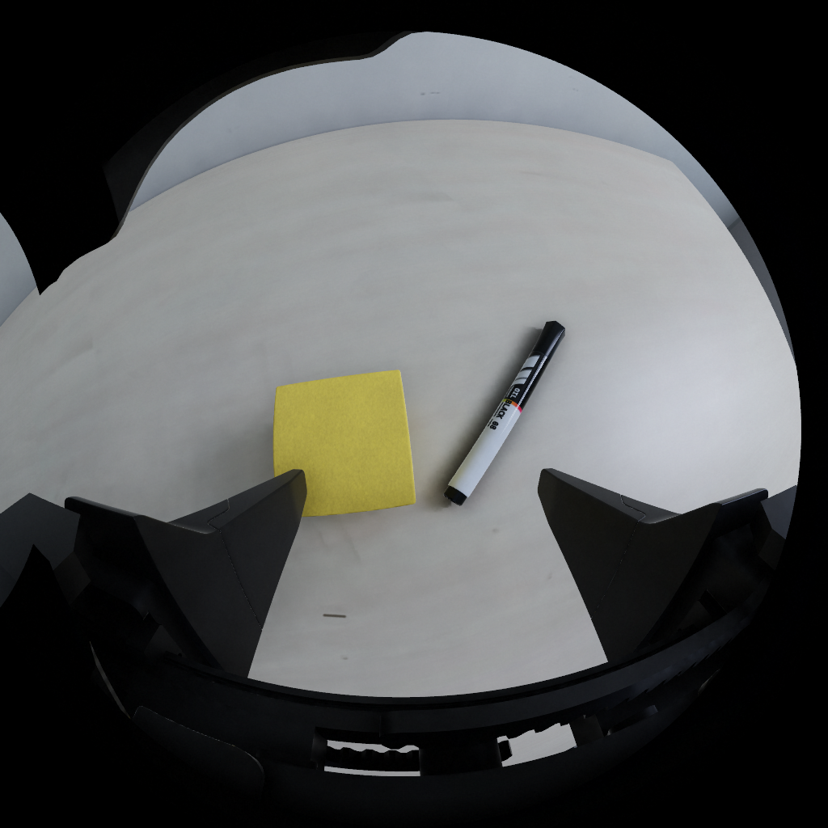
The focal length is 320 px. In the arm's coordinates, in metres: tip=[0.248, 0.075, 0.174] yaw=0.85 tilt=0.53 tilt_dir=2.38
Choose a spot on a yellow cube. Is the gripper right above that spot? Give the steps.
Yellow cube: pixel (350, 411)
Spot straight below the gripper: (413, 485)
Error right in the picture ≈ -0.031 m
Error up in the picture ≈ 0.032 m
Picture right, in the arm's axes = (cos(yaw), sin(yaw)) = (cos(0.85), sin(0.85)) = (0.660, 0.751)
Picture up, in the arm's axes = (-sin(yaw), cos(yaw)) = (-0.751, 0.660)
Move = error right * picture right + error up * picture up = -0.031 * (0.660, 0.751) + 0.032 * (-0.751, 0.660) = (-0.044, -0.002) m
Goal = tip + move = (0.248, 0.075) + (-0.044, -0.002) = (0.204, 0.073) m
Length of the move = sqrt((-0.044)^2 + (-0.002)^2) = 0.044 m
Lined up (within 0.02 m)? 0.044 >= 0.02, so no
